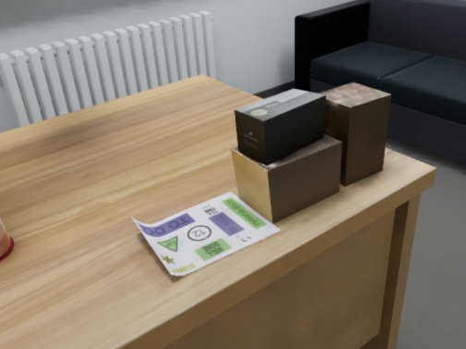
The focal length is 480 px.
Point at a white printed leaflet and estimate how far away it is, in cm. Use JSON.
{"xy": [219, 232], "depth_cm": 72.0}
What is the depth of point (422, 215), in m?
2.02
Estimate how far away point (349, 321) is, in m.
0.97
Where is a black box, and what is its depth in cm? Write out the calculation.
Pixel: (279, 137)
Endpoints: (237, 142), (325, 111)
Size in pixels = sqrt((325 - 237)**2 + (142 - 111)**2) = 93 px
Real size ~ 14.6 cm
Depth = focal length * real size / size in pixels = 480 * 14.6 / 93 = 75.4 cm
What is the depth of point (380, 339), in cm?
108.2
